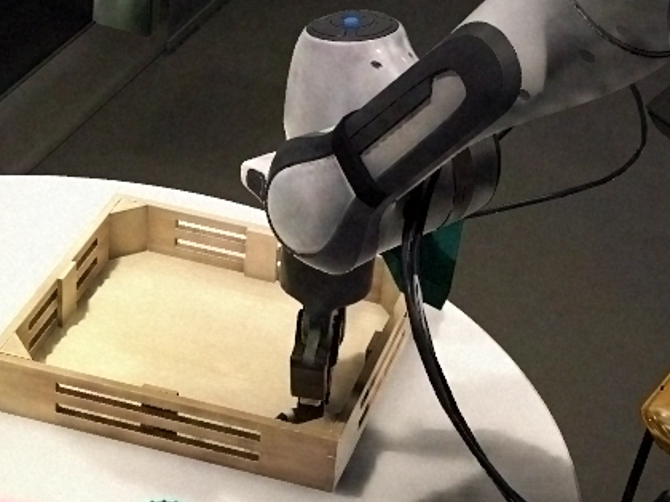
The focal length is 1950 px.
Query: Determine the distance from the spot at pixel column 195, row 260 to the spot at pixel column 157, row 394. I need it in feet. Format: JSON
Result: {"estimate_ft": 0.9}
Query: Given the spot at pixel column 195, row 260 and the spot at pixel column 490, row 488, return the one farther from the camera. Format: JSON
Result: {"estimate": "spot at pixel column 195, row 260"}
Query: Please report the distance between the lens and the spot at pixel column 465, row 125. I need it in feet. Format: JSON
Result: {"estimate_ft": 4.0}
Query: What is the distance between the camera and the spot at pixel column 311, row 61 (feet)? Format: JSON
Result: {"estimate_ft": 4.6}
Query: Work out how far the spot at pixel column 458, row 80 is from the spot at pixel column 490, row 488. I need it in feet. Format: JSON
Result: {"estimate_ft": 1.5}
